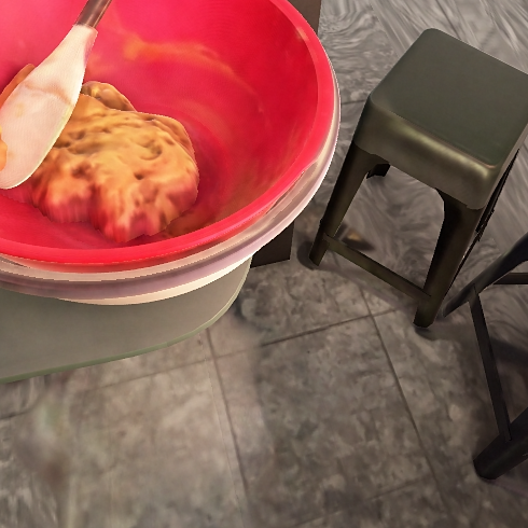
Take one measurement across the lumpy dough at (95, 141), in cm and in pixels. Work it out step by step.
True size ~ 10.0 cm
Edge pixels: (56, 222), (120, 93)
Size in the image = sqrt((120 - 56)**2 + (222 - 93)**2) = 144 px
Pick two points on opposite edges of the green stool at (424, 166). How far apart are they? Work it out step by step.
True size ~ 46.9 cm
Edge pixels: (373, 274), (480, 49)
Size in the image = sqrt((480 - 373)**2 + (274 - 49)**2) = 249 px
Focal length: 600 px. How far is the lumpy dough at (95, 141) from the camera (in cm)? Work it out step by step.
Distance from the camera = focal length * true size / size in the image = 600 * 10.0 / 144 = 41.7 cm
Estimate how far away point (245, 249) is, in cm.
31.1
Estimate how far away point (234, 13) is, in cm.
42.6
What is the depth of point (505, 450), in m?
1.036
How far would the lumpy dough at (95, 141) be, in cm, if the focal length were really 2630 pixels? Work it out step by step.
Distance from the camera = focal length * true size / size in the image = 2630 * 10.0 / 144 = 182.6 cm
